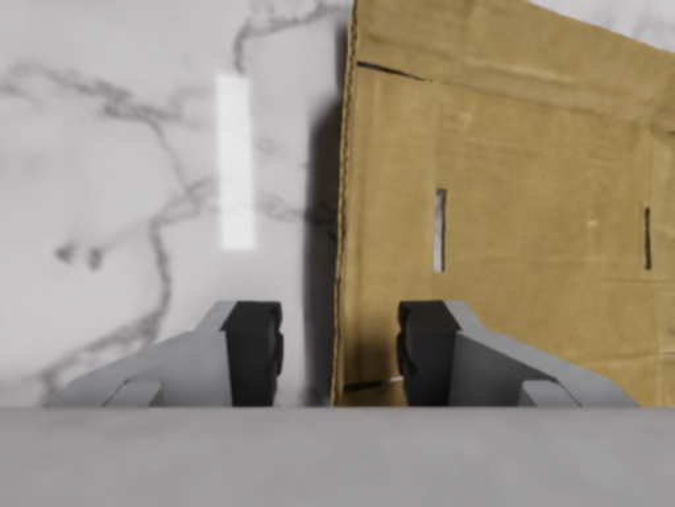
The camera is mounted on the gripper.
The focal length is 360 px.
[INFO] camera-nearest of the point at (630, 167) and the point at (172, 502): point at (172, 502)
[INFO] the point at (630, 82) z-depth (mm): 147
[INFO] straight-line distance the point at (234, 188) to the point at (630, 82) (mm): 162
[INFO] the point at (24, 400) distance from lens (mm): 90
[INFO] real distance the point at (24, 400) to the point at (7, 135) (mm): 66
